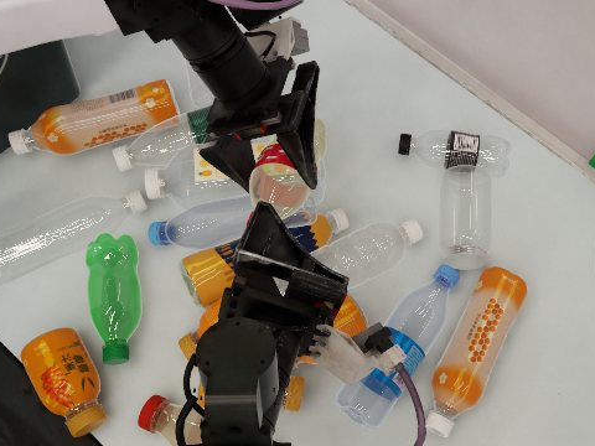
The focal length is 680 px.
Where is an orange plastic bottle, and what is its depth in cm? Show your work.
Position in the image: (88, 124)
Opposite edges: (21, 143), (174, 97)
Apparent span = sqrt((174 - 21)^2 + (143 - 97)^2) = 160 px
Physical span ≈ 20.6 cm
Distance = focal length * physical span / apparent span = 680 * 20.6 / 160 = 87.6 cm
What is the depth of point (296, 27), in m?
0.709
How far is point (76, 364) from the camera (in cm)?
77.1
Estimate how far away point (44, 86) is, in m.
0.913
